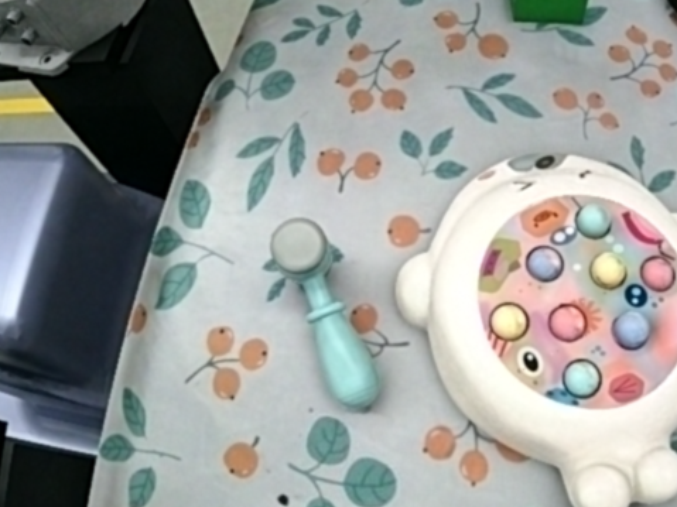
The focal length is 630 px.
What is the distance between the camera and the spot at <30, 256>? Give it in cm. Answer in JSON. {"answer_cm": 51.6}
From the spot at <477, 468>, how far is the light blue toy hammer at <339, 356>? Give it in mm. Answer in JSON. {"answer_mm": 118}
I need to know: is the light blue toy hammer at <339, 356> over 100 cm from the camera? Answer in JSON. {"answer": false}
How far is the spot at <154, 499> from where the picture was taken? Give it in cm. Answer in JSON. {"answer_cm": 41.6}
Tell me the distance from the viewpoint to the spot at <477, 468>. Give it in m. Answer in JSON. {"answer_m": 0.393}
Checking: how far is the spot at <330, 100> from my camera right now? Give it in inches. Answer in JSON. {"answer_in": 20.5}
